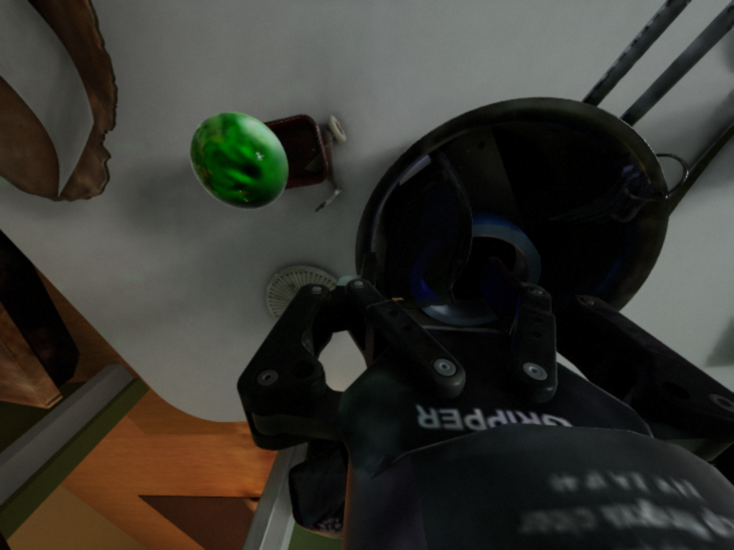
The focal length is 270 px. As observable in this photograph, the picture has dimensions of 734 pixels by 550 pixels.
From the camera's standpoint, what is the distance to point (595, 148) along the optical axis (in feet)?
0.465

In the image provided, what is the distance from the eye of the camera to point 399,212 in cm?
18.0

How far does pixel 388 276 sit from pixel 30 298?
0.652 meters

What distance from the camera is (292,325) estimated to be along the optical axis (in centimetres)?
9.6

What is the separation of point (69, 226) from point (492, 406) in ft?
1.527

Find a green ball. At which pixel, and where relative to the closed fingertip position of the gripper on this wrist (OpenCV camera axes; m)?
(251, 164), offset (-0.111, -0.063, -0.001)

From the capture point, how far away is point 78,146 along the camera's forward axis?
0.672 feet

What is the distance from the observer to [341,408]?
0.074m

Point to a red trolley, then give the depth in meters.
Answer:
[307,158], 0.223 meters

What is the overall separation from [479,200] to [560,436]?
183 mm

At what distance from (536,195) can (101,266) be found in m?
0.483

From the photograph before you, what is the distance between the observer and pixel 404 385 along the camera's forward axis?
77 millimetres

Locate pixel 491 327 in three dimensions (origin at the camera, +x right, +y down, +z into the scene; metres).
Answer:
(0.104, 0.044, 0.225)

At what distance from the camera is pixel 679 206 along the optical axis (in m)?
0.232

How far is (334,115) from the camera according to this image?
228 mm

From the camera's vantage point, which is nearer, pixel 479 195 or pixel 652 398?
pixel 652 398

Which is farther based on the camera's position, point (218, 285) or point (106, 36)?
point (218, 285)

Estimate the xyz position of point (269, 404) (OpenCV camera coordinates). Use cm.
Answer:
(-2.6, 3.5, 7.3)

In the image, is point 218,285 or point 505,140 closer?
point 505,140
